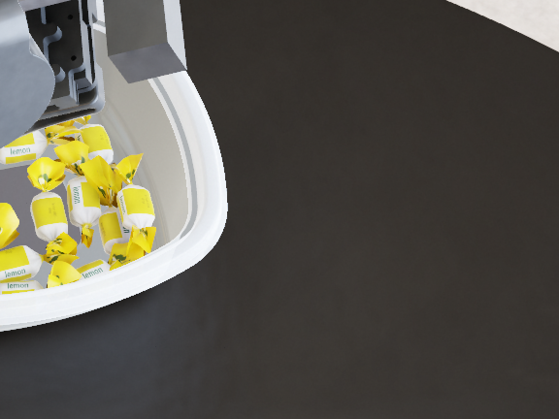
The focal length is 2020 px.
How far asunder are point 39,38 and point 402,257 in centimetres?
21.9

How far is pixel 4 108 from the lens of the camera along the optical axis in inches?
29.63

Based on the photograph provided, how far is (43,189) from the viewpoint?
949 millimetres

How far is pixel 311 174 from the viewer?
98.8 cm

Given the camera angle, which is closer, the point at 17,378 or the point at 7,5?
the point at 7,5

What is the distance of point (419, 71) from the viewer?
1.03 metres

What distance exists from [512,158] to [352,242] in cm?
10.1

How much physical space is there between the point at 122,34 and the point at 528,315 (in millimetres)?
265

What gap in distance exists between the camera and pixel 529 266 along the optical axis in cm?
97.2

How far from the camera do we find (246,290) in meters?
0.94

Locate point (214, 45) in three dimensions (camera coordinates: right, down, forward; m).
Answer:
(-0.033, -0.084, 1.027)

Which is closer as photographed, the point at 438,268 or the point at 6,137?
the point at 6,137

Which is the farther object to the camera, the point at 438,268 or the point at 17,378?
the point at 438,268

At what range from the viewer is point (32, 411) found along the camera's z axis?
89.3 centimetres

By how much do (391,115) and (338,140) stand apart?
33mm

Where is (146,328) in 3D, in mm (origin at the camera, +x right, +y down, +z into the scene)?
(-61, 54, 925)

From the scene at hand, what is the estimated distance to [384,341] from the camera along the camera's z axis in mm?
937

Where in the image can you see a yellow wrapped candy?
(49, 177)
